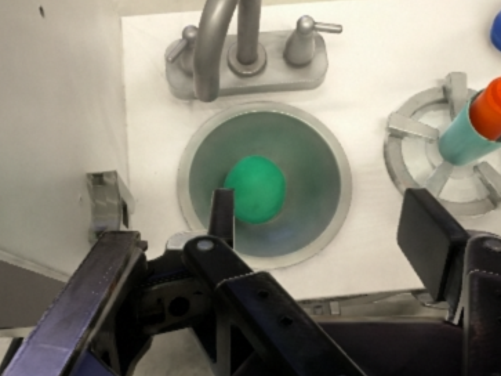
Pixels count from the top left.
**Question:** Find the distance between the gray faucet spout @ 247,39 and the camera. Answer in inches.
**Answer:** 16.1 inches

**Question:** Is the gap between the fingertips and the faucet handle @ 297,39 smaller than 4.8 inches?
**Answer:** no

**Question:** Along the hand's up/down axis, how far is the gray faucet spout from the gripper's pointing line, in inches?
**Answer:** 0.9 inches up

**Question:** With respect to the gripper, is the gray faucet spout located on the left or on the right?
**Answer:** left

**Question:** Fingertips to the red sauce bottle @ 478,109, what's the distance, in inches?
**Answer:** 10.7 inches

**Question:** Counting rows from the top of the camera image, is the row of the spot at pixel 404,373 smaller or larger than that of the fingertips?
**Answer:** larger

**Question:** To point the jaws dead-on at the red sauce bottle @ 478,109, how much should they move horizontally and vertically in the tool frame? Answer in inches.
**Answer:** 6.4 inches right, 0.8 inches down

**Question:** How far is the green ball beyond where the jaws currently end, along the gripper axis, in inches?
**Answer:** 10.2 inches

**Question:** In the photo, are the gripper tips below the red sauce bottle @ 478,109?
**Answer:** yes

